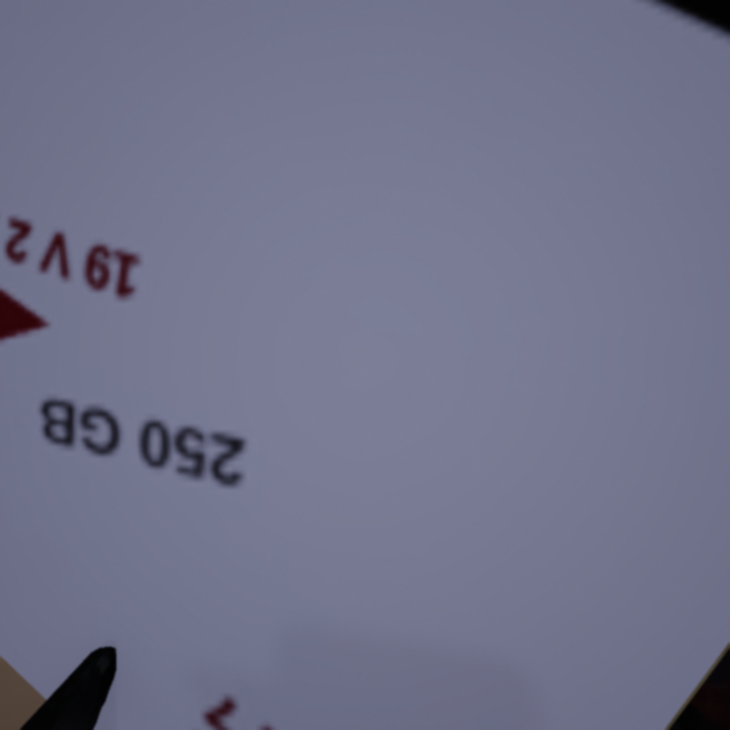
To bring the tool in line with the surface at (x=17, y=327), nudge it left.
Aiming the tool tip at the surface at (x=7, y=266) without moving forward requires 3.0 inches to the left and 2.7 inches up.
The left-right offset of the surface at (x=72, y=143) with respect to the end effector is 2.3 inches to the left.
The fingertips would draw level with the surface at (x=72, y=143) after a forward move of 1.2 inches.
